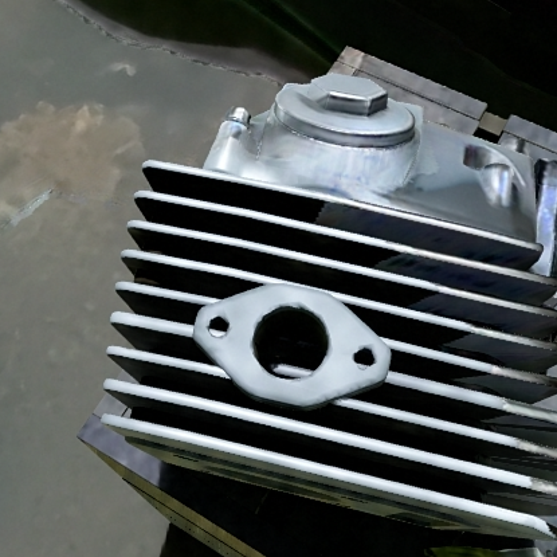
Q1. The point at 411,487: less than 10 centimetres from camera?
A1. No

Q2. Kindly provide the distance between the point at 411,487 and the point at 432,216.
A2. 8.9 centimetres

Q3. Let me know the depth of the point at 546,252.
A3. 26.6 centimetres

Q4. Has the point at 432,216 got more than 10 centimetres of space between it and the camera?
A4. Yes

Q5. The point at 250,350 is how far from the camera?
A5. 22.5 centimetres

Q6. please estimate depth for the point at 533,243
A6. 24.4 centimetres

